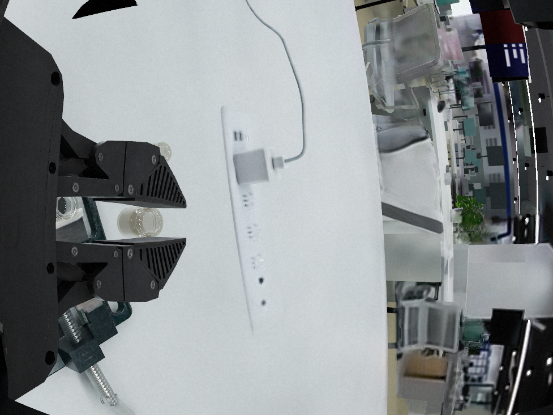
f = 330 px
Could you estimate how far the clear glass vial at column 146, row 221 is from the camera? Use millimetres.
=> ~219 millimetres
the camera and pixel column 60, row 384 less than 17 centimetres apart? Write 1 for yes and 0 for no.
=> 0
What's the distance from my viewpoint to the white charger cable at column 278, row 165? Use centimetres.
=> ~38.2 centimetres
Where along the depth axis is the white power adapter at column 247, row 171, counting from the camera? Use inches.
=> ~15.7 inches
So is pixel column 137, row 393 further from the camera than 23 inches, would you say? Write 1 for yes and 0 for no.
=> 0
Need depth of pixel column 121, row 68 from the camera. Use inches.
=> ~10.8 inches
